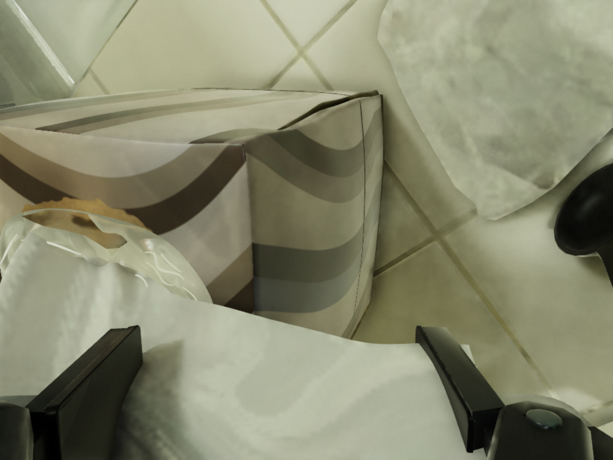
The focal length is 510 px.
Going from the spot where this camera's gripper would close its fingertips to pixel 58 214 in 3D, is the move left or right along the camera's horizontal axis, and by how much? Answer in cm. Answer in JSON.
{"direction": "left", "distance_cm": 6.9}

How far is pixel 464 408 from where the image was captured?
79 millimetres

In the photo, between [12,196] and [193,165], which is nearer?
[193,165]

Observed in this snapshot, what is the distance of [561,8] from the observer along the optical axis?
0.626ft

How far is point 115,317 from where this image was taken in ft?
0.45

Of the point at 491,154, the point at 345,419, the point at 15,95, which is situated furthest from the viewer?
the point at 15,95

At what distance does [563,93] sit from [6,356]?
210 mm

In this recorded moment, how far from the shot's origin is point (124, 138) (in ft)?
0.45

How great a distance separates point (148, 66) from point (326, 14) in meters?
0.11

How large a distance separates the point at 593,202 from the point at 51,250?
0.679 ft

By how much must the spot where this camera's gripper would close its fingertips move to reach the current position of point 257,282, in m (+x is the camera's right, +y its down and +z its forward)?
(-0.007, -0.016, 0.019)

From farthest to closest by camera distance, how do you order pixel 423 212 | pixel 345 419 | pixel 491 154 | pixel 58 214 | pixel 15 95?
1. pixel 15 95
2. pixel 423 212
3. pixel 491 154
4. pixel 58 214
5. pixel 345 419

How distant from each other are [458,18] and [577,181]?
0.278 ft

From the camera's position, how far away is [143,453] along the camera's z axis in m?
0.09

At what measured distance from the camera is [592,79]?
0.20 m

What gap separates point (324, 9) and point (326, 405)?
19.4cm

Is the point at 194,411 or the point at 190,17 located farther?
the point at 190,17

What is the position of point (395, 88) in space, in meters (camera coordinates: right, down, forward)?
(0.041, -0.065, 0.234)

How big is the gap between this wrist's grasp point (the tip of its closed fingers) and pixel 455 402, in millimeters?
48

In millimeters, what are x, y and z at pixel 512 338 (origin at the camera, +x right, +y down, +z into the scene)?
(101, 53, 251)

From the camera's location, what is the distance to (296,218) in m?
0.16

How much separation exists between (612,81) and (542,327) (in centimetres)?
11.4

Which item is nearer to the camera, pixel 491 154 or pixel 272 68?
pixel 491 154

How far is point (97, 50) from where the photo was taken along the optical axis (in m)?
0.31

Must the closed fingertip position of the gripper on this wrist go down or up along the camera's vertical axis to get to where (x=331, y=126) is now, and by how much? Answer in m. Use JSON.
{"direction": "up", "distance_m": 0.067}

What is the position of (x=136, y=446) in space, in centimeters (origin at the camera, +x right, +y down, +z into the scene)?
(-3.1, 4.0, 9.4)

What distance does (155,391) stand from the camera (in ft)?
0.34
